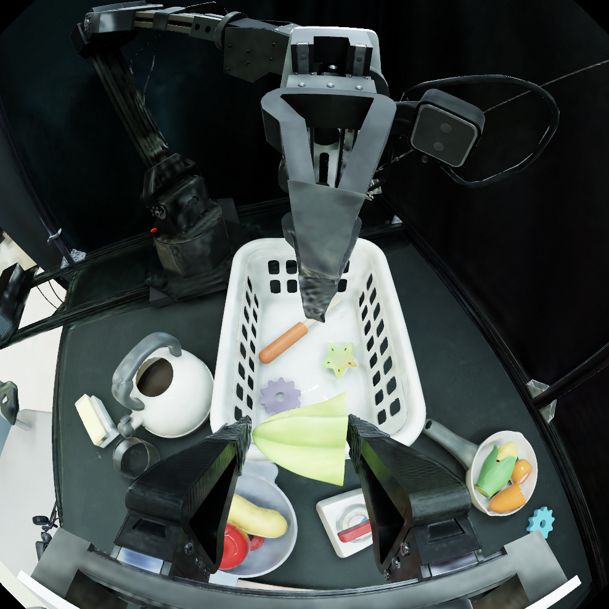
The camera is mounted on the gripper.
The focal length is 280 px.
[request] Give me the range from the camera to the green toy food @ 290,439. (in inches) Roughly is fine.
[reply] ~5 in
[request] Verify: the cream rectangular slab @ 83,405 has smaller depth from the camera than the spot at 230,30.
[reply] No
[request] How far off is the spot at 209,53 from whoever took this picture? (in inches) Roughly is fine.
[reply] ~14 in
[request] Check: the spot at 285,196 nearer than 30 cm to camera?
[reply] No
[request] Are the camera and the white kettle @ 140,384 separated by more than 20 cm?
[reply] Yes
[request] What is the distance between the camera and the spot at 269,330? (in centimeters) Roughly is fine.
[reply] ~41 cm
